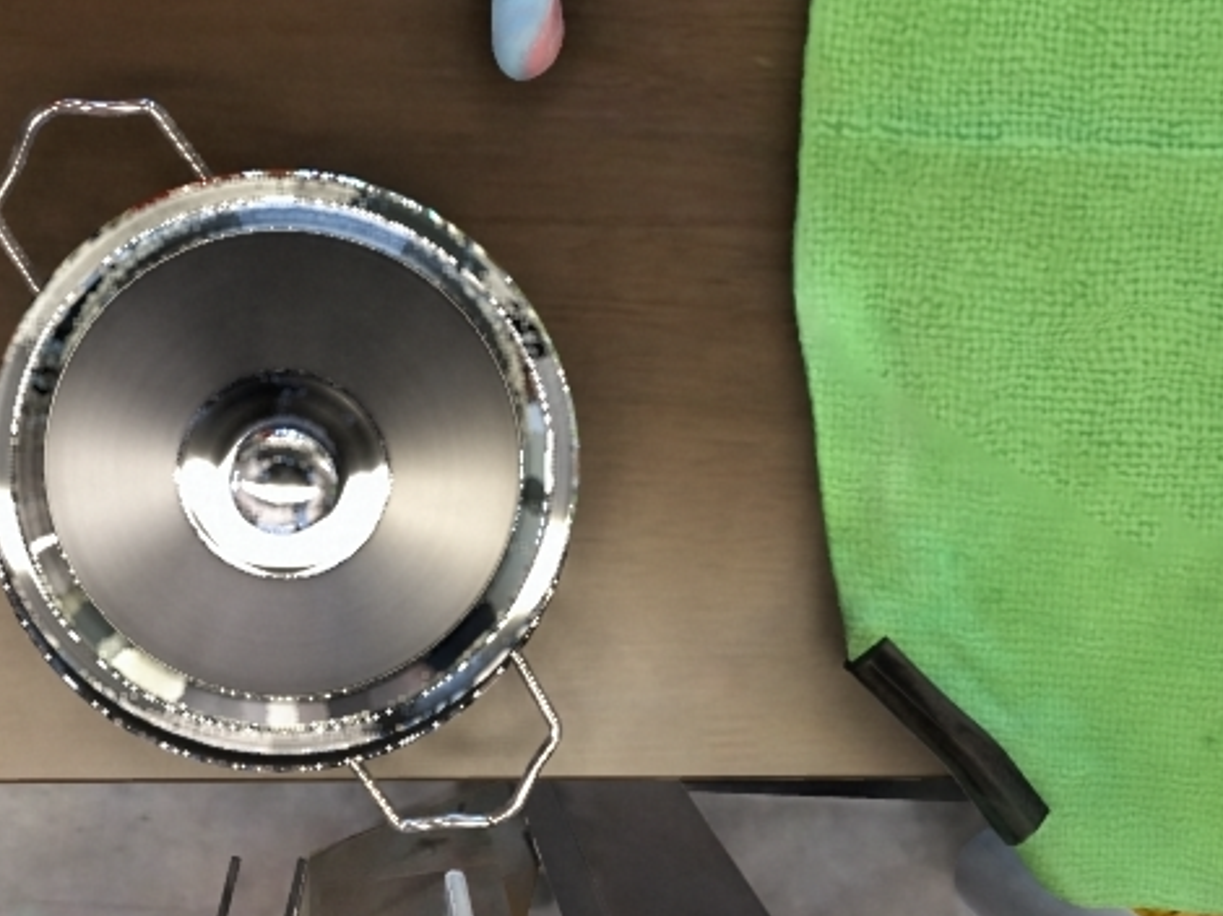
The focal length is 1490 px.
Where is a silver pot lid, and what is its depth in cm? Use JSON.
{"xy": [204, 425], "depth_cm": 24.4}
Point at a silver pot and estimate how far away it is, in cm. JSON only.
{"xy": [79, 680], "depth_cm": 25.4}
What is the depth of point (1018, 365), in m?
0.281
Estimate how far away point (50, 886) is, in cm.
102.1
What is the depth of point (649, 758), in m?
0.294
